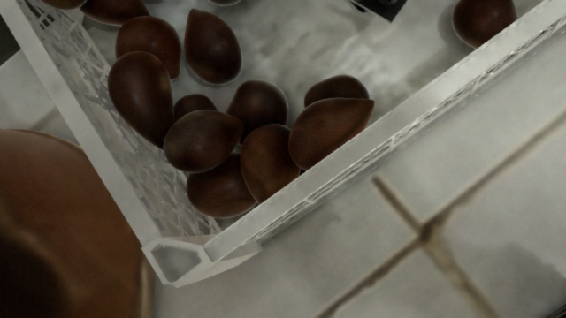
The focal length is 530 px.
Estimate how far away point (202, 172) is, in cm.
40.7
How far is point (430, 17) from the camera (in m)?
0.44
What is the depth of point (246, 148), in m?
0.38
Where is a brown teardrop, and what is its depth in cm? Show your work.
Position in the image: (218, 134)
Edges: (174, 167), (228, 113)
Size in pixels = √((228 − 174)² + (167 − 113)²) = 76 px
True size ≈ 5.9 cm
Distance from the camera = focal length × true size / size in pixels = 530 × 5.9 / 76 = 41.1 cm
